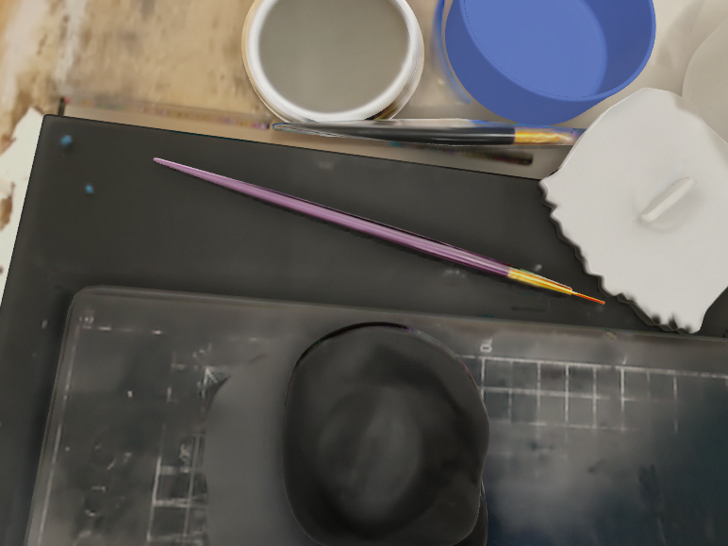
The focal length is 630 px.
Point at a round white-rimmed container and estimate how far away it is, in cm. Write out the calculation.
Location: (296, 57)
Edges: (241, 45), (422, 39)
Apparent size = sqrt((422 - 241)^2 + (45 - 39)^2) = 181 px
True size: about 7.2 cm
Distance from the camera = focal length * true size / apparent size = 630 * 7.2 / 181 = 25.1 cm
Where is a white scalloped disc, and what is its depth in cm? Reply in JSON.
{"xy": [667, 221], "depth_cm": 23.5}
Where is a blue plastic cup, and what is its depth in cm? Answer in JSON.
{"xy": [593, 31], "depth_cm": 27.7}
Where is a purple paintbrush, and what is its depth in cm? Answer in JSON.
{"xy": [388, 231], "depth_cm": 21.8}
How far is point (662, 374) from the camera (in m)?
0.224
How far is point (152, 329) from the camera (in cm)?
20.2
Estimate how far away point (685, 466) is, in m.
0.219
